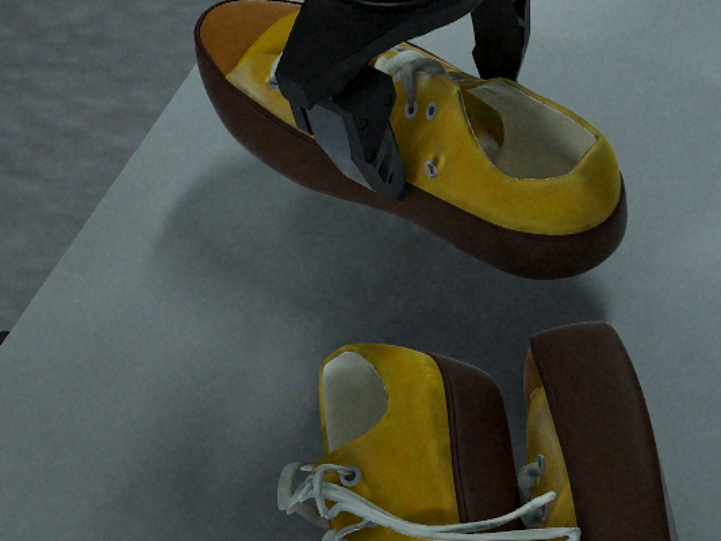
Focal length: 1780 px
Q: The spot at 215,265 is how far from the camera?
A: ~865 millimeters
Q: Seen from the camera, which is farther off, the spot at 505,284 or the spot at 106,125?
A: the spot at 106,125
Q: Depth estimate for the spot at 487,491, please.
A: ~676 millimeters
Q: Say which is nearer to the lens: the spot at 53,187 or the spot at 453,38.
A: the spot at 453,38
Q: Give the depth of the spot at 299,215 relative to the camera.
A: ~873 millimeters
